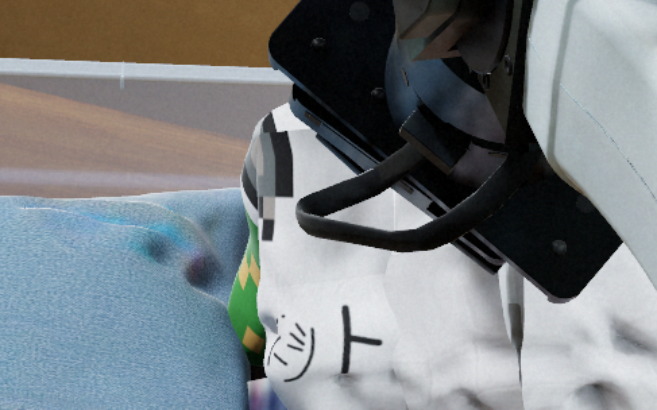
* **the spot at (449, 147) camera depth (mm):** 940
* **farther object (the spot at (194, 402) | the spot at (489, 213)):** spot at (194, 402)
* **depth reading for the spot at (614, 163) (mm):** 779
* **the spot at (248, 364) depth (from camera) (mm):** 1164
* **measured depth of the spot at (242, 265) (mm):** 1161
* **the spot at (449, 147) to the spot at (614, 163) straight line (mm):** 164
